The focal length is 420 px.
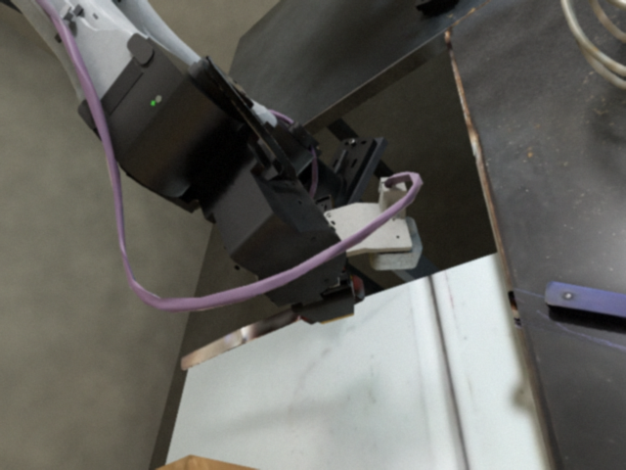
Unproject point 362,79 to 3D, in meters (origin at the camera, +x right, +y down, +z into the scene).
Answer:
(0.087, -0.273, 0.737)

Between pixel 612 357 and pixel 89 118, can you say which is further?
pixel 612 357

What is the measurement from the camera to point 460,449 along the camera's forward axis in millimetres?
428

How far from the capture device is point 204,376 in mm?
788

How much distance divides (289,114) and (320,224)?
2.231ft

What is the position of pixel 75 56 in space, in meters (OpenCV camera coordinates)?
(-0.143, -0.108, 0.253)

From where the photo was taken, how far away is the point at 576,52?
450 mm

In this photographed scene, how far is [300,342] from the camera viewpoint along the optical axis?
662 millimetres

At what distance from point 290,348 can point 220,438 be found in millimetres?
186

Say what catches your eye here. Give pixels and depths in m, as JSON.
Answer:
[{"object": "blue handled knife", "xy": [604, 305], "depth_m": 0.303}, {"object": "large wire whisk", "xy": [592, 51], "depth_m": 0.304}]

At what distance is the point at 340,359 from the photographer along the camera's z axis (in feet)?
1.940

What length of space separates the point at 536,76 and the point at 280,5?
42.61 inches

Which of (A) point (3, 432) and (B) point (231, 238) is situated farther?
(A) point (3, 432)

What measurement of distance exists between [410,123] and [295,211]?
1.962m

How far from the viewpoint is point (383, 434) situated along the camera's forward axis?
492 millimetres

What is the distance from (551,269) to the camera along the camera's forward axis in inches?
13.99

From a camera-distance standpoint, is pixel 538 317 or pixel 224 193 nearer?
pixel 224 193

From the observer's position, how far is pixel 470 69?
1.818 feet
